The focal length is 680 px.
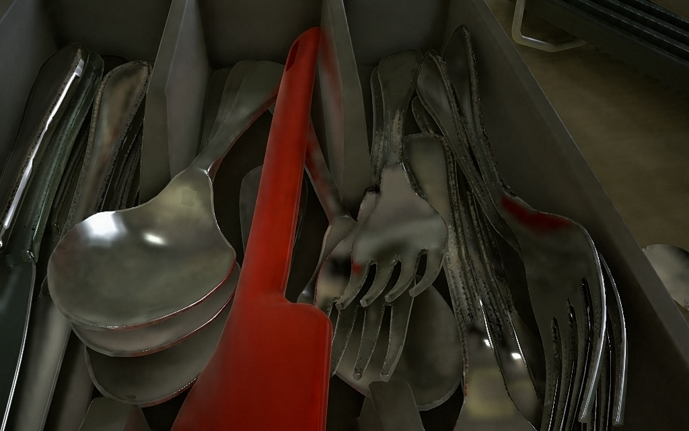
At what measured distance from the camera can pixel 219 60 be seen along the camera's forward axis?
0.313m

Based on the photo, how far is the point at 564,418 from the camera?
0.134 meters

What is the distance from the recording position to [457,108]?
0.247m

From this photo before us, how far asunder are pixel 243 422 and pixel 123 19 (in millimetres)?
227

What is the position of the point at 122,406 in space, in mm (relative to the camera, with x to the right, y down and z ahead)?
(-49, 42, 149)

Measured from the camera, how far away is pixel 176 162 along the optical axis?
21.9 centimetres

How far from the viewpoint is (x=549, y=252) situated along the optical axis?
178 mm

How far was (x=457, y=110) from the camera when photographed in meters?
0.246

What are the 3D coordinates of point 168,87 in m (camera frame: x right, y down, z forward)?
(-0.056, -0.041, 0.217)

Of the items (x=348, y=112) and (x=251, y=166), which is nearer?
(x=348, y=112)

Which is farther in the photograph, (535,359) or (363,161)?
(363,161)

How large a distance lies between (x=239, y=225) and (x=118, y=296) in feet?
0.238

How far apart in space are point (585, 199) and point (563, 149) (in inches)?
0.83

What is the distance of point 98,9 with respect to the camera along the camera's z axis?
296 mm

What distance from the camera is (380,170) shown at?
0.220 m

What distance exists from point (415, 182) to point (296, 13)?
0.121m

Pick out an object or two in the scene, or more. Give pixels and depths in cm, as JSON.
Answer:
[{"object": "cutlery", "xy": [125, 278], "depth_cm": 17.1}, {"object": "red spatula", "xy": [263, 342], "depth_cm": 14.0}, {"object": "fork", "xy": [556, 248], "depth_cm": 17.5}]

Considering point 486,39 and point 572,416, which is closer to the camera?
point 572,416
